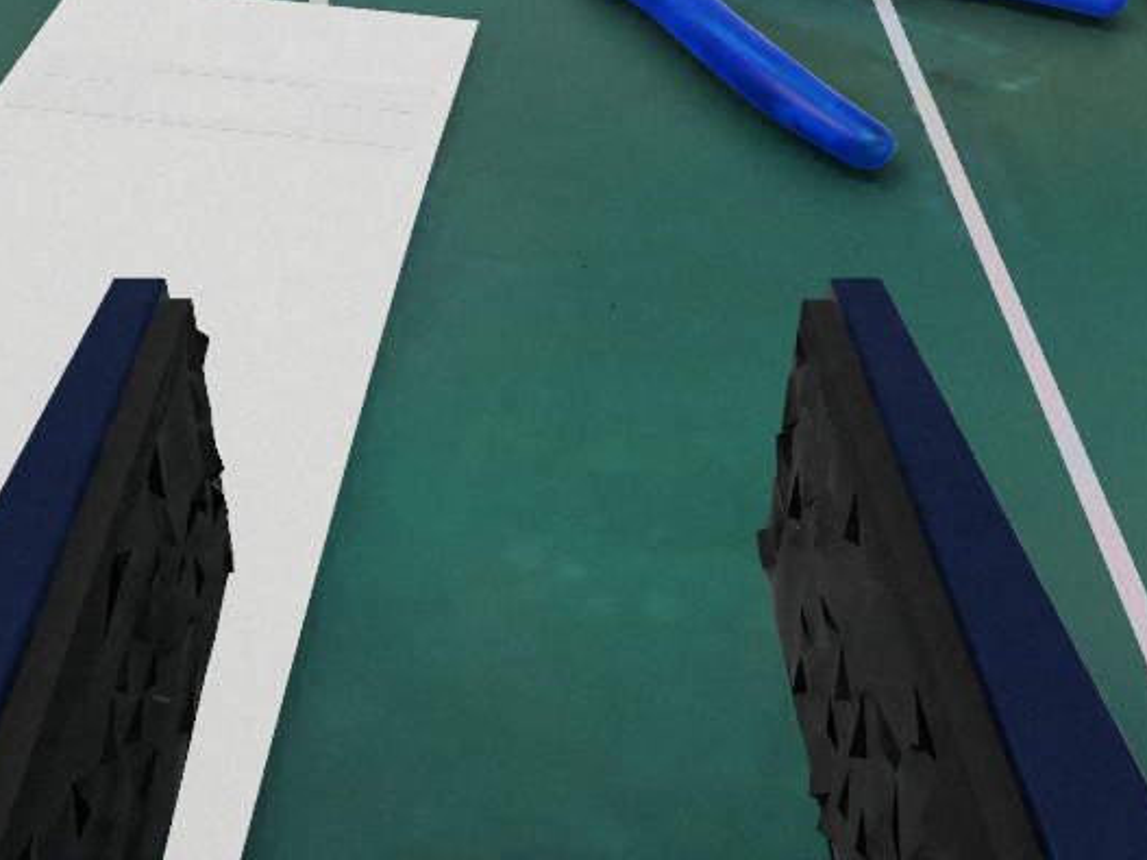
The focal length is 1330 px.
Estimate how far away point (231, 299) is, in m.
0.226
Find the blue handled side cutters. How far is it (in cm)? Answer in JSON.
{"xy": [741, 57], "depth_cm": 26.6}
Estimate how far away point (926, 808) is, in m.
0.064
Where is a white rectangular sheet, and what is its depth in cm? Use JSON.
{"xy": [75, 96], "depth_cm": 27.0}
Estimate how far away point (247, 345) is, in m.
0.217
